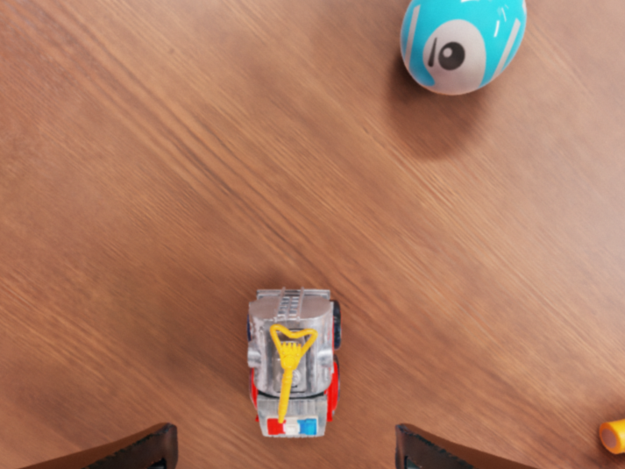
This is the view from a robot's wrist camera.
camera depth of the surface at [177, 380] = 0.287 m.
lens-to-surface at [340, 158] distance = 0.248 m.
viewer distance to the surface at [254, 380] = 0.223 m.
